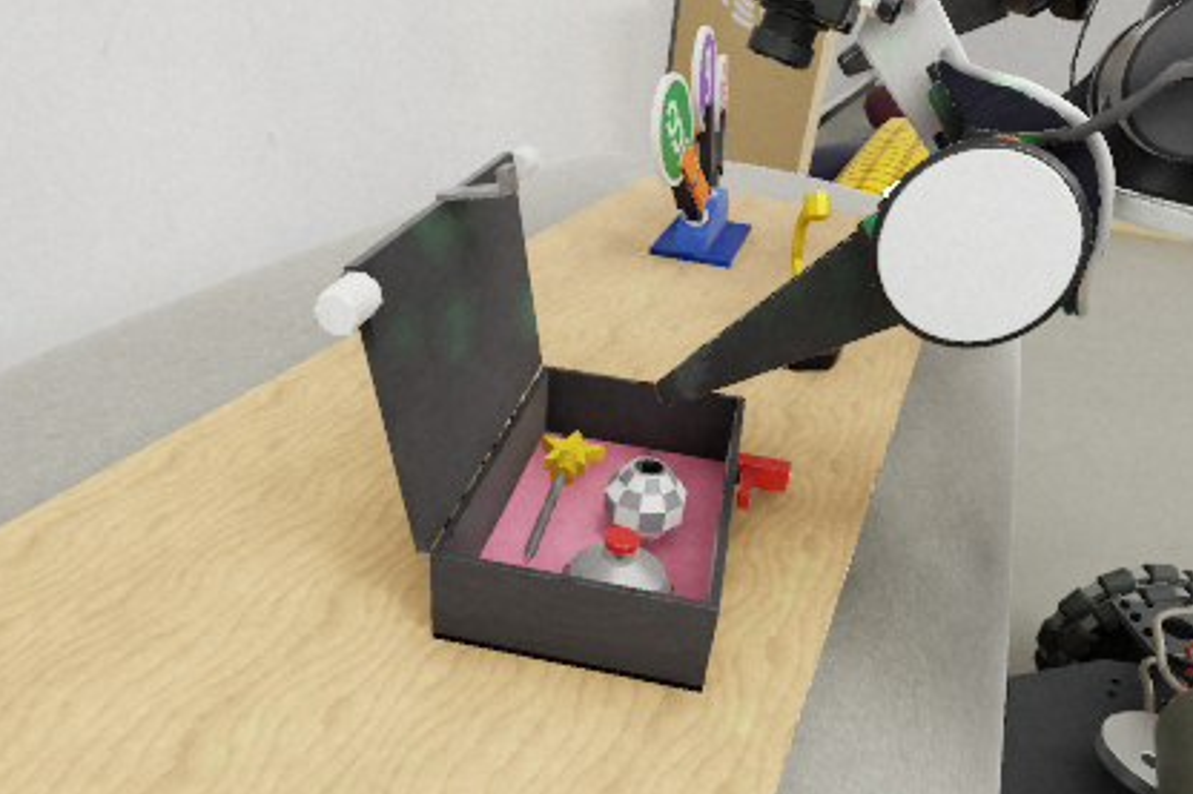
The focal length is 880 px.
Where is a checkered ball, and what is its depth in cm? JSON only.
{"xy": [655, 491], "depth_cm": 30.2}
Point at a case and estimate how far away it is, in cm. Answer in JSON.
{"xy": [466, 328], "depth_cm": 28.1}
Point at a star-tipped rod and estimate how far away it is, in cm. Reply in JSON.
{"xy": [563, 468], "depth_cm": 34.0}
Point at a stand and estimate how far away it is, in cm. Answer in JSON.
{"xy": [724, 239], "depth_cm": 62.7}
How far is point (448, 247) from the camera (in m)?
0.27
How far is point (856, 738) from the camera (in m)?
0.31
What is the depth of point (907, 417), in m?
0.50
